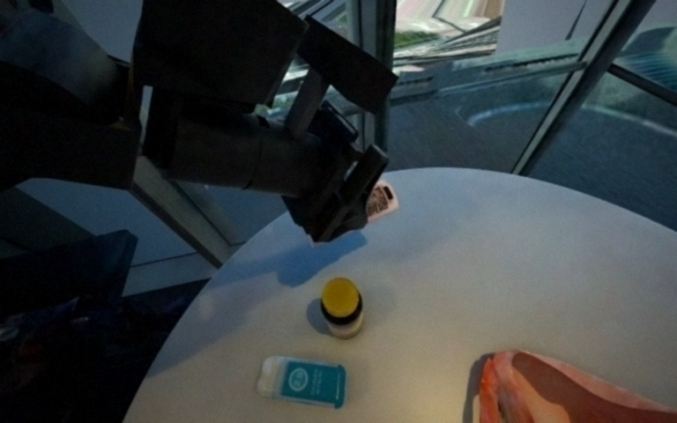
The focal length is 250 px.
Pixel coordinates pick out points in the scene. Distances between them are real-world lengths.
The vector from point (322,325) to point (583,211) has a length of 49 centimeters.
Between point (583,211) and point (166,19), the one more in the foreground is point (166,19).
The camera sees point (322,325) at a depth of 36 centimeters.
